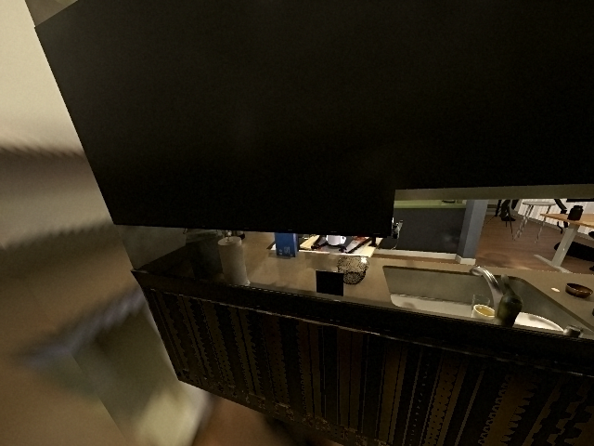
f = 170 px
Can you tell me whether the spot at (361, 159) or the small brown container seen at (581, 290) is closer to the camera?

The spot at (361, 159)

I'd like the distance from the camera to the spot at (427, 386). Give it in inches.

~30.0 inches

Is the separation between the paper towel roll seen at (231, 271) and the camera under 70 inches? (yes/no)

Yes

How far would I have to move to get from the paper towel roll seen at (231, 271) to the small brown container seen at (581, 290) in a straight line in inches?

~69.6 inches

